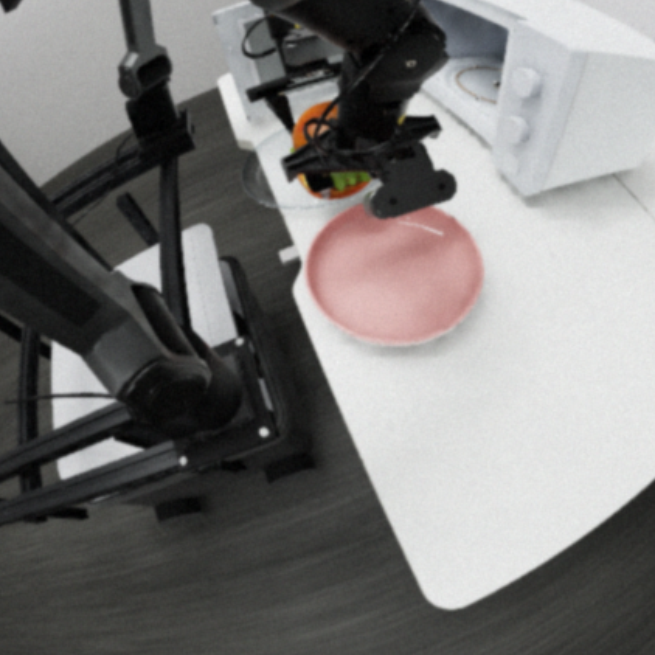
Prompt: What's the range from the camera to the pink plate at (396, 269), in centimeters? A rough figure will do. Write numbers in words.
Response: forty-three centimetres

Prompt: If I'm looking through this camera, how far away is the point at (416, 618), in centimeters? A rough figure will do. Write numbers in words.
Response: eighty centimetres

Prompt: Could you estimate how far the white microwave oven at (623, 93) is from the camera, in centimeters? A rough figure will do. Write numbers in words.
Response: thirty centimetres

